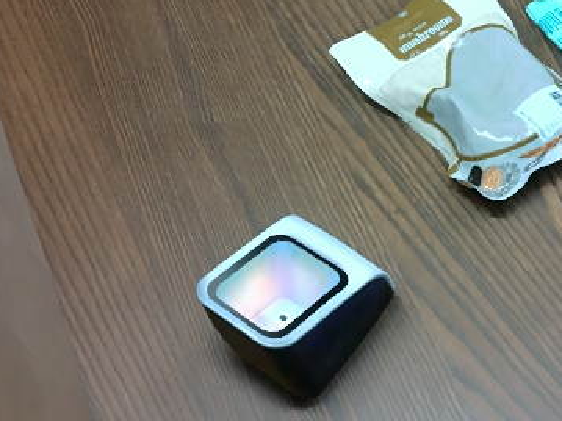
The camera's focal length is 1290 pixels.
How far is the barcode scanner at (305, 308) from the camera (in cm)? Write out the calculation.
Physical size ≈ 11.1 cm
Endpoints: (231, 256), (358, 346)
Apparent size = √((358 - 231)² + (346 - 256)²) = 156 px
Distance = focal length · physical size / apparent size = 1290 · 11.1 / 156 = 91.8 cm
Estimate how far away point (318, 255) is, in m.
0.915
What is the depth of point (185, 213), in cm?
103.3
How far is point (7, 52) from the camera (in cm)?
116.5
